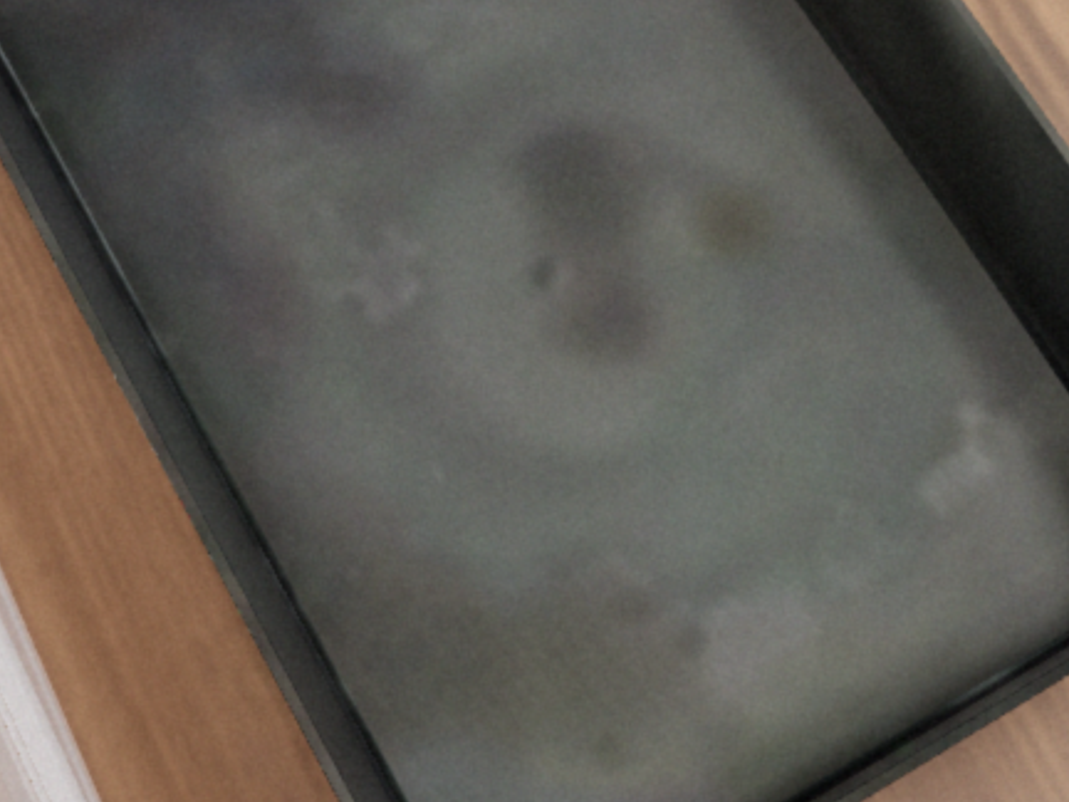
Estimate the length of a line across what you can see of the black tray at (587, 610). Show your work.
Physical size ~ 19.3 cm
Opposite edges: (156, 453), (974, 19)
Size in the image = sqrt((974 - 156)**2 + (453 - 19)**2) = 926 px
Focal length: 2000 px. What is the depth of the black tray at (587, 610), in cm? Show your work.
Distance = focal length * physical size / size in the image = 2000 * 19.3 / 926 = 41.7 cm
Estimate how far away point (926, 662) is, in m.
0.412
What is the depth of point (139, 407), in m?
0.380
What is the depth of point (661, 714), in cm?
40.6
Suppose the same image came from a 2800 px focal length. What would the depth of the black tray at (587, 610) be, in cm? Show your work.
Distance = focal length * physical size / size in the image = 2800 * 19.3 / 926 = 58.4 cm
